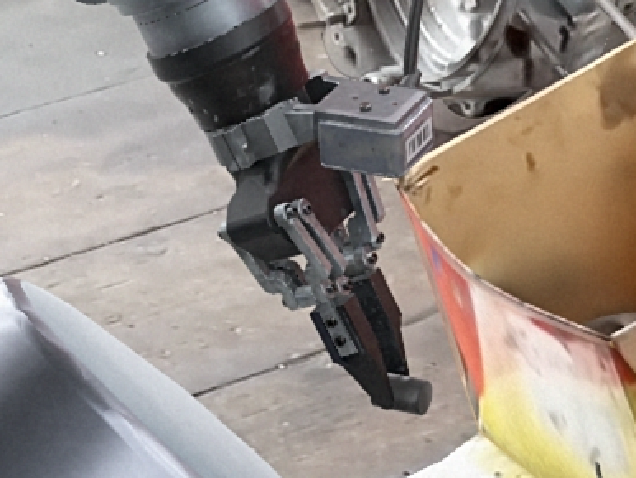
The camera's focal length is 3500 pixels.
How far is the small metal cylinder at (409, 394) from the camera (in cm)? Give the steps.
True size ~ 1.9 cm
Opposite edges: (392, 391), (431, 399)
Size in the image = sqrt((431 - 392)**2 + (399 - 391)**2) = 40 px
Distance from the camera = focal length * true size / size in the image = 3500 * 1.9 / 40 = 166.2 cm
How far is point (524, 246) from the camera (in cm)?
189.5
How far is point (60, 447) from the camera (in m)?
0.621
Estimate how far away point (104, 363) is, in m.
0.638
